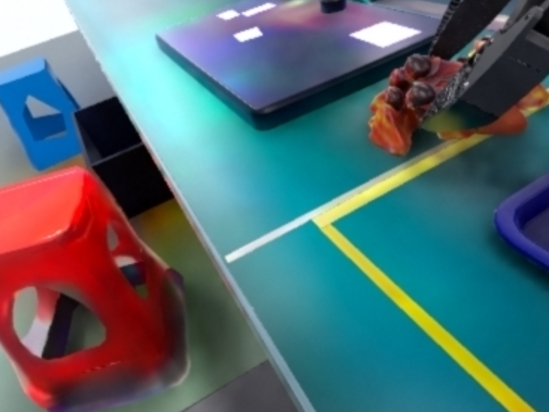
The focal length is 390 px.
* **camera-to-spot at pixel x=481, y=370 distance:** 0.186 m
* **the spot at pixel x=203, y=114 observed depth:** 0.435 m
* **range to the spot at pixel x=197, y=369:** 1.031 m
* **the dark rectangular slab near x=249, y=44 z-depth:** 0.511 m
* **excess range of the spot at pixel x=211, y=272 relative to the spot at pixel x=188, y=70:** 0.751 m
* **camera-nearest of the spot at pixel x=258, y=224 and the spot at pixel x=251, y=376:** The spot at pixel x=258, y=224
